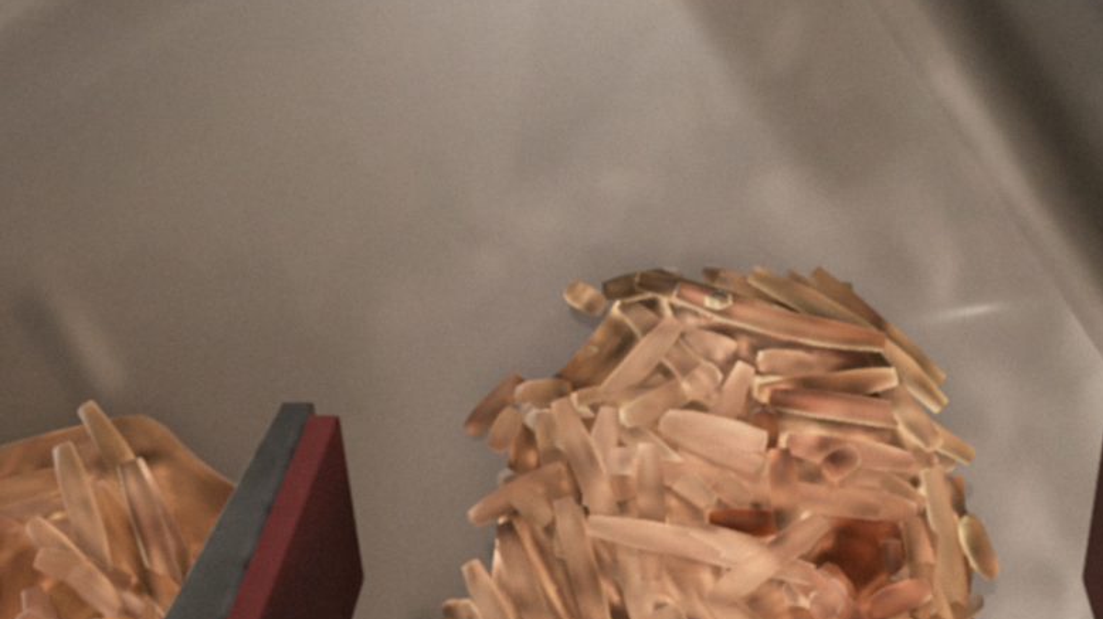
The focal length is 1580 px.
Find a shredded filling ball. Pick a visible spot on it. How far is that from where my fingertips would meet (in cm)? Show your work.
Where the fingertips would meet: pixel (723, 498), depth ≈ 17.9 cm
Shredded filling ball: pixel (773, 614), depth ≈ 18.9 cm
Ahead = object depth - fingertip depth = 18.9 - 17.9 = 1.0 cm
Right of the fingertips ≈ 0.6 cm
Down from the fingertips ≈ 1.5 cm
Total distance = √(ahead² + right² + down²) = √(1.0² + 0.6² + 1.5²) = 1.9 cm
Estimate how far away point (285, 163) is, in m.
0.228
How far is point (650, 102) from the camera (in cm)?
22.9
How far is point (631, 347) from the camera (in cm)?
21.0
